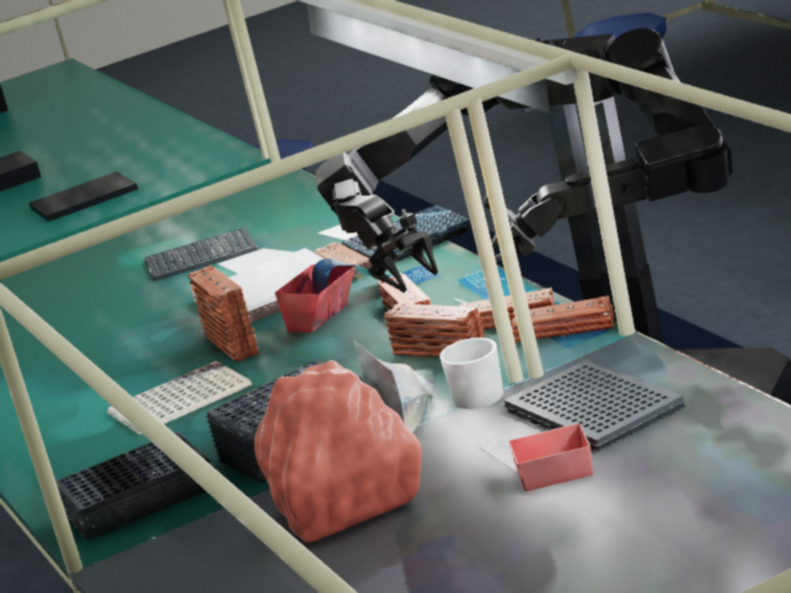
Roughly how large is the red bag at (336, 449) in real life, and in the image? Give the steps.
True span ≈ 27.8 cm
Endpoints: (304, 370), (366, 519)
Apparent span = √((366 - 304)² + (519 - 370)²) = 161 px
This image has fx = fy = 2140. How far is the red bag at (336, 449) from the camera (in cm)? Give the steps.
Depth = focal length · true span / apparent span = 2140 · 27.8 / 161 = 369.5 cm
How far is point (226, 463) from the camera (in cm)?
405.7
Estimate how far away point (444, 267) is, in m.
4.75
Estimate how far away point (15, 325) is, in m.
5.02
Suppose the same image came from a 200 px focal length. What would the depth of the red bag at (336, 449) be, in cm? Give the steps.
Depth = focal length · true span / apparent span = 200 · 27.8 / 161 = 34.5 cm
